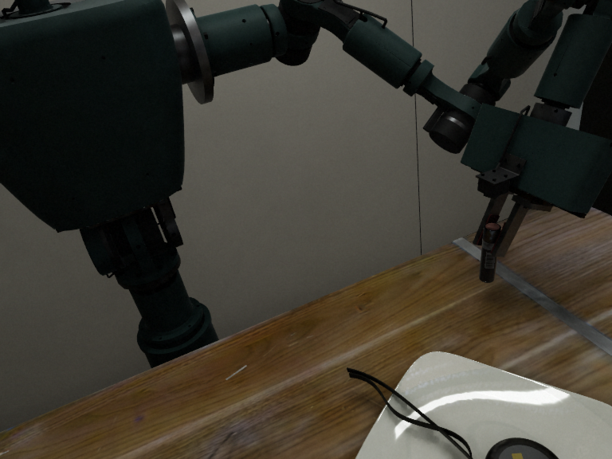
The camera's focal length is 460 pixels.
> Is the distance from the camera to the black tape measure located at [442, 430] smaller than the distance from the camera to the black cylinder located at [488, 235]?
Yes
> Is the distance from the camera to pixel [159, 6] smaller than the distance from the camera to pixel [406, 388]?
No
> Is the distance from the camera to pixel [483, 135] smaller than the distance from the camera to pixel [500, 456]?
No
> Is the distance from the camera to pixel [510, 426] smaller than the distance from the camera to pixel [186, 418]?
Yes
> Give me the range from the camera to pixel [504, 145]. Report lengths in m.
0.505 metres
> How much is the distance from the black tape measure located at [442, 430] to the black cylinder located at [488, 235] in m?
0.225 metres
